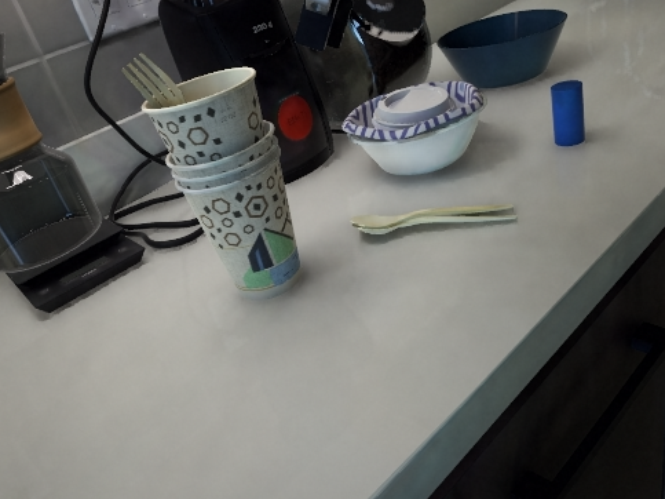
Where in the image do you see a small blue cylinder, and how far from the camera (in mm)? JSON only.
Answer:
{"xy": [573, 106], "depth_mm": 575}

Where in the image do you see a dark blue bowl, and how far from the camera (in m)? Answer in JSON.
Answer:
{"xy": [467, 46], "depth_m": 0.886}

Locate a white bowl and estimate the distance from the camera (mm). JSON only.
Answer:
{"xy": [408, 163], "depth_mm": 610}

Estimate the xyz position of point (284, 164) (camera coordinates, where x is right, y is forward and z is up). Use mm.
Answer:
(-57, 686, 100)

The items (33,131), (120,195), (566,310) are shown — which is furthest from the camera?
(120,195)

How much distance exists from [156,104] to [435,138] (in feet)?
0.913

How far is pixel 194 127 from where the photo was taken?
0.407 meters

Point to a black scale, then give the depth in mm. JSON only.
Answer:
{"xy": [72, 273], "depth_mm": 600}

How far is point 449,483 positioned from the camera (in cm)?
35.6

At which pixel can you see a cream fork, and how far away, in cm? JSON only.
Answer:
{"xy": [161, 86], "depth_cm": 43.0}

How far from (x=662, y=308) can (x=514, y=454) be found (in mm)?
253

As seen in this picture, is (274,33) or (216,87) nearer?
(216,87)

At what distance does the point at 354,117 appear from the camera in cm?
65.6

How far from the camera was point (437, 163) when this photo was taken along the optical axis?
2.002 feet

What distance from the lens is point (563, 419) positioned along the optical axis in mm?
447

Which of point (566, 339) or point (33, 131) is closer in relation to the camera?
point (566, 339)

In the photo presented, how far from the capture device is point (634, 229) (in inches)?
18.08

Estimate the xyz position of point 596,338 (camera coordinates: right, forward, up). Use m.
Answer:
(0.207, 0.455, -0.069)

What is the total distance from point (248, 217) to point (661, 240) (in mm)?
357

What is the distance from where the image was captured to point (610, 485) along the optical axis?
0.573 meters

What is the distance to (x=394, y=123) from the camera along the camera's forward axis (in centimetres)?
61.0

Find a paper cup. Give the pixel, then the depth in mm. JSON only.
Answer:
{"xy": [186, 133], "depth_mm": 410}

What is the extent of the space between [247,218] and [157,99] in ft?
0.360
